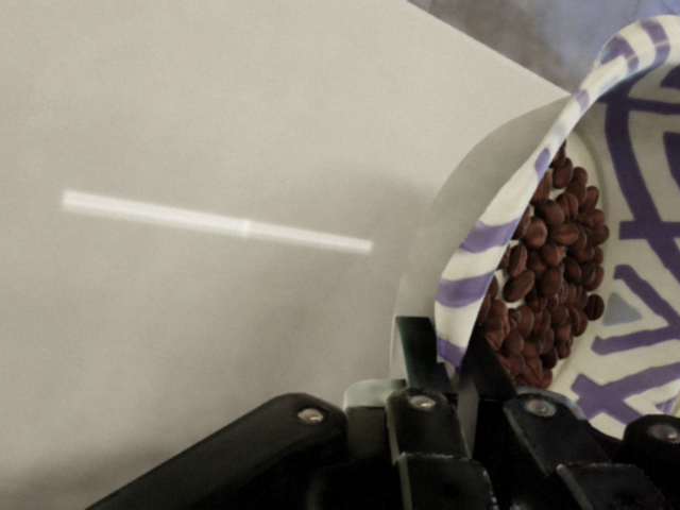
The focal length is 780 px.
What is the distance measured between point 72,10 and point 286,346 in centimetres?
12.1

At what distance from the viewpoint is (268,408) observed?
121mm

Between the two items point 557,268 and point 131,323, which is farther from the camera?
point 557,268

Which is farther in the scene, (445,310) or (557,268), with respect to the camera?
(557,268)

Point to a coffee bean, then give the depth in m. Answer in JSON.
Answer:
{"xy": [584, 201], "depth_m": 0.239}

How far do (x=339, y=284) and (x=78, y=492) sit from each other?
0.103 m

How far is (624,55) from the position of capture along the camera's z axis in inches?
6.52

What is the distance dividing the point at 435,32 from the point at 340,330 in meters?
0.105

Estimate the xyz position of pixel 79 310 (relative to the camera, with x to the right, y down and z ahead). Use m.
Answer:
(-0.064, 0.014, 0.189)

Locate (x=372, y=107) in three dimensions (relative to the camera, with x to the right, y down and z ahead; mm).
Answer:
(10, -47, 249)

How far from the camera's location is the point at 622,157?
0.771 feet

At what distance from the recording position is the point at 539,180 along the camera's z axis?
14.9 cm

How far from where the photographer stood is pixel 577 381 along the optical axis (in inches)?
10.06

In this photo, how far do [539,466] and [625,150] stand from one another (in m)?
0.145

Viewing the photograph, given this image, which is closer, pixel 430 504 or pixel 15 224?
pixel 430 504

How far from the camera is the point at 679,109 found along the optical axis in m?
0.215

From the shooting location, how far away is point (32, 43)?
16.4 centimetres

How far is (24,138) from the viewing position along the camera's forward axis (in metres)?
0.168
